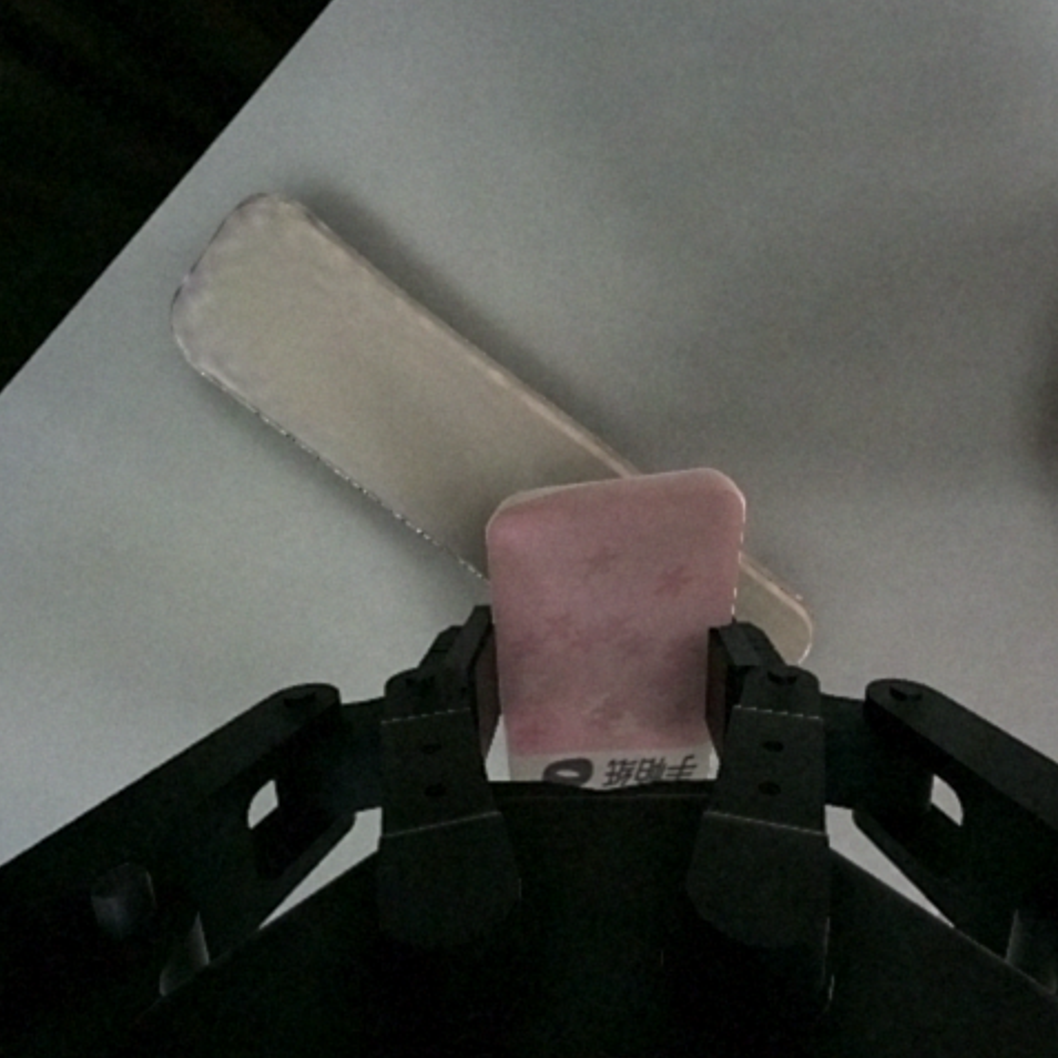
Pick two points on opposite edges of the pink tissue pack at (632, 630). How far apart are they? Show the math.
True span: about 5.0 cm
Opposite edges: (497, 643), (731, 621)
Apparent span = sqrt((731 - 497)^2 + (643 - 621)^2) = 235 px
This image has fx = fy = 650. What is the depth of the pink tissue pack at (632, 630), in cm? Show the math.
Depth = focal length * true span / apparent span = 650 * 5.0 / 235 = 13.8 cm
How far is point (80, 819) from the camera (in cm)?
7.7
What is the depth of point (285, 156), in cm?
17.7
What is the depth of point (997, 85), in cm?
17.1
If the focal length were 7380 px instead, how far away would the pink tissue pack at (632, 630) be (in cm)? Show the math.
Depth = focal length * true span / apparent span = 7380 * 5.0 / 235 = 157.0 cm
